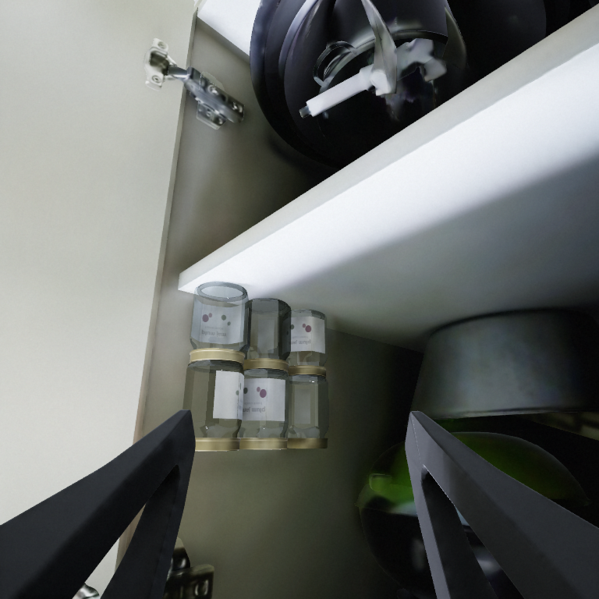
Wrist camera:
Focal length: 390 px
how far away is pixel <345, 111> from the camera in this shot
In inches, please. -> 18.4in.
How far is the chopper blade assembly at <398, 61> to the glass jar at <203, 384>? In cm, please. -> 33.1cm.
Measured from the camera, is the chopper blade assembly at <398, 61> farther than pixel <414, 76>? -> No.
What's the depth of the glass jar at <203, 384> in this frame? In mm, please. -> 310mm.
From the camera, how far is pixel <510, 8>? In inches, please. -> 15.6in.
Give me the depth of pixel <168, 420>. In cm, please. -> 10.1cm.
